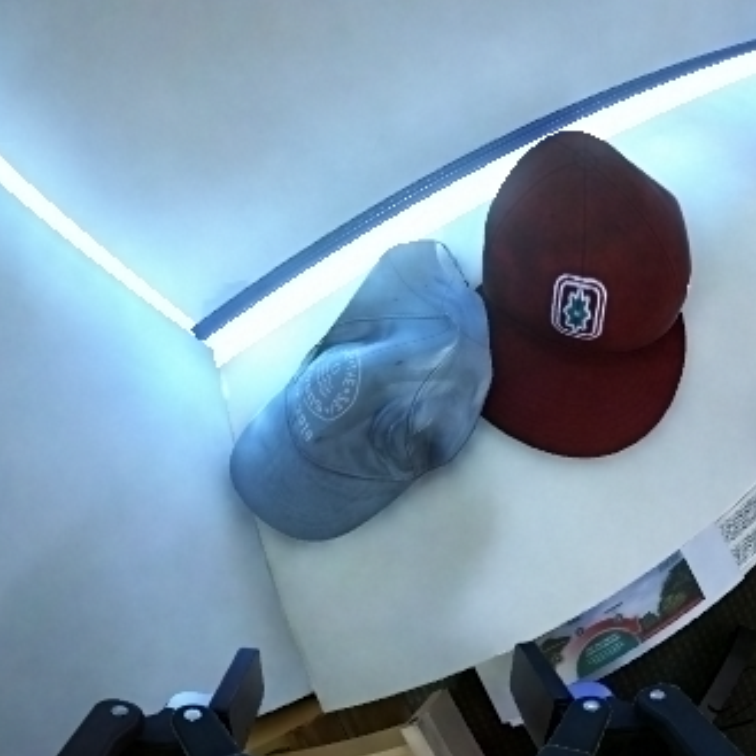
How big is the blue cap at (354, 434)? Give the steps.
True size ≈ 24.7 cm
Opposite edges: (279, 530), (470, 289)
Apparent size = √((470 − 279)² + (530 − 289)²) = 308 px
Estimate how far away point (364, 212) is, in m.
0.381
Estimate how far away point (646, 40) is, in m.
0.294
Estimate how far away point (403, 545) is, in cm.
28.7
